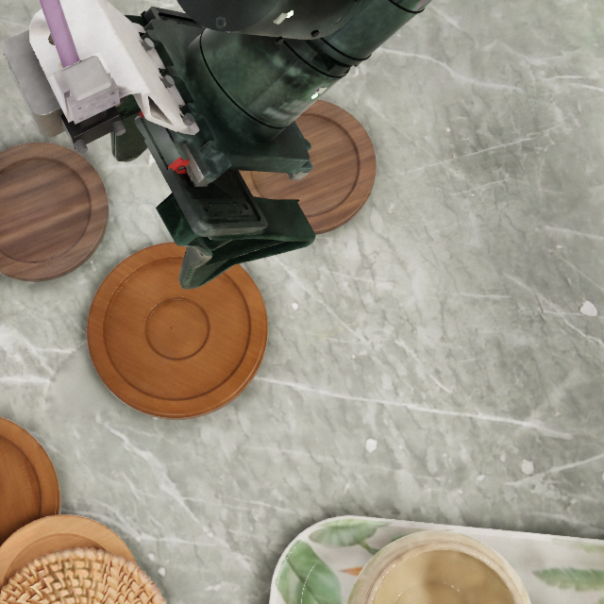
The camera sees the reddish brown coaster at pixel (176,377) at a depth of 33.6 inches.
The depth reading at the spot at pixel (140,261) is 34.3 inches.
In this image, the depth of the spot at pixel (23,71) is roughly 22.3 inches.
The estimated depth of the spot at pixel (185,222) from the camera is 23.5 inches.
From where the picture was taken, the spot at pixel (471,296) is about 34.5 inches away.
